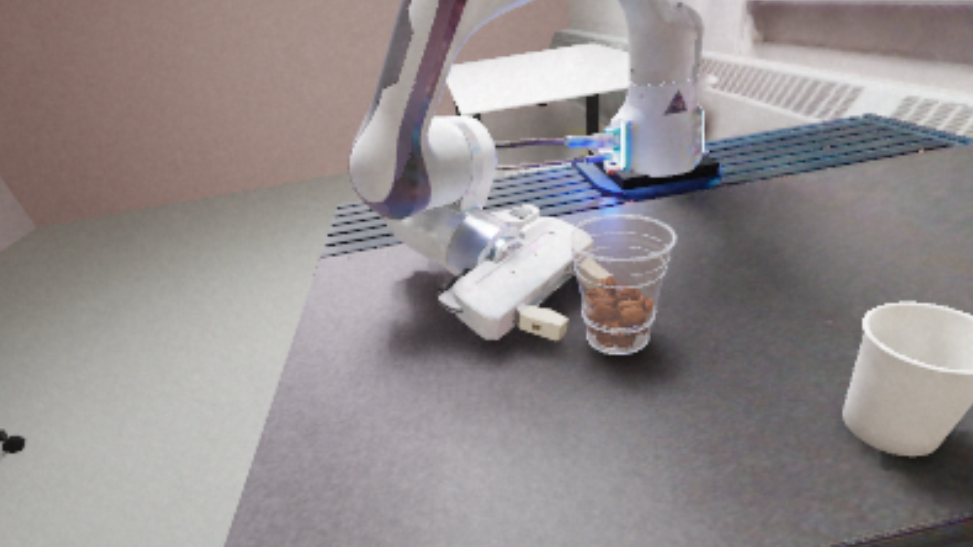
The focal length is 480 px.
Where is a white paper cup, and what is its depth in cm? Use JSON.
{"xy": [892, 380], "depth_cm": 34.0}
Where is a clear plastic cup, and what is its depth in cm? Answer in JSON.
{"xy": [636, 247], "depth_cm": 50.1}
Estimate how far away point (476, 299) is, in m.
0.509
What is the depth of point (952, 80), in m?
1.290
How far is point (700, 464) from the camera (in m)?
0.383
